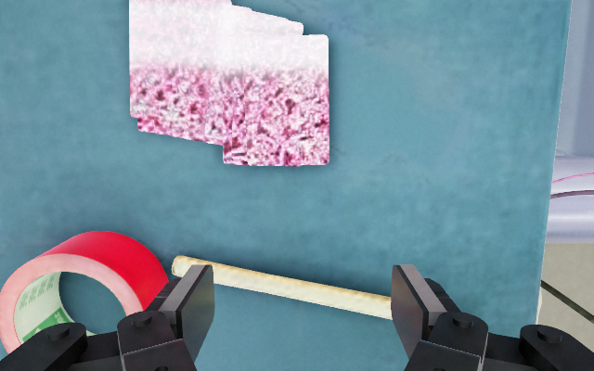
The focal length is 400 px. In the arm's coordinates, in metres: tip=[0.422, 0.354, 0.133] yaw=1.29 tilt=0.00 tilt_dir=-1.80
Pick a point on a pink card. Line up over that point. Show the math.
Pink card: at (274, 122)
Spot straight below the gripper: (303, 199)
Error right in the image: about -0.020 m
Error up in the image: about 0.057 m
Image right, in the arm's axes = (cos(yaw), sin(yaw)) = (cos(1.29), sin(1.29)) = (0.277, 0.961)
Image up, in the arm's axes = (-sin(yaw), cos(yaw)) = (-0.961, 0.277)
Move = error right * image right + error up * image up = -0.020 * (0.277, 0.961) + 0.057 * (-0.961, 0.277) = (-0.060, -0.003) m
Target = tip + move = (0.422, 0.354) + (-0.060, -0.003) = (0.362, 0.351) m
Distance to move = sqrt((-0.060)^2 + (-0.003)^2) = 0.060 m
Lined up before moving (within 0.02 m)? 0.060 >= 0.02, so no
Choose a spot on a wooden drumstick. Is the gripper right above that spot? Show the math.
Wooden drumstick: at (334, 300)
Spot straight below the gripper: (303, 199)
Error right in the image: about 0.023 m
Error up in the image: about -0.072 m
Image right, in the arm's axes = (cos(yaw), sin(yaw)) = (cos(1.29), sin(1.29)) = (0.277, 0.961)
Image up, in the arm's axes = (-sin(yaw), cos(yaw)) = (-0.961, 0.277)
Move = error right * image right + error up * image up = 0.023 * (0.277, 0.961) + (-0.072) * (-0.961, 0.277) = (0.076, 0.002) m
Target = tip + move = (0.422, 0.354) + (0.076, 0.002) = (0.498, 0.356) m
Distance to move = sqrt(0.076^2 + 0.002^2) = 0.076 m
Lined up (within 0.02 m)? 0.076 >= 0.02, so no
